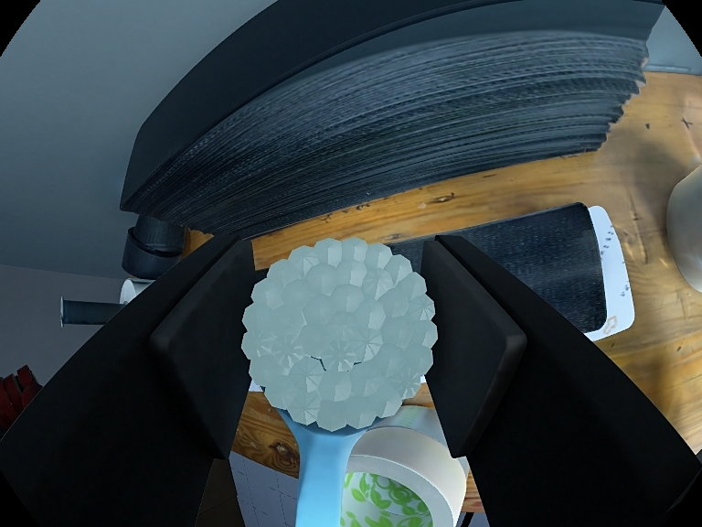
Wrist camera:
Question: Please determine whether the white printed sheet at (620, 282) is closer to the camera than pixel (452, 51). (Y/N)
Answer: N.

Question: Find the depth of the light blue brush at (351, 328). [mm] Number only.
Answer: 42

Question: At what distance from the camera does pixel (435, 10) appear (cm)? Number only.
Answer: 7.5

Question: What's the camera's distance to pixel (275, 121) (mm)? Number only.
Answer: 146

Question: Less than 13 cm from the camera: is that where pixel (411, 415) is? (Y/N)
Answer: N.

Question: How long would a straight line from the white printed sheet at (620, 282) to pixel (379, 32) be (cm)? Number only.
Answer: 23.4

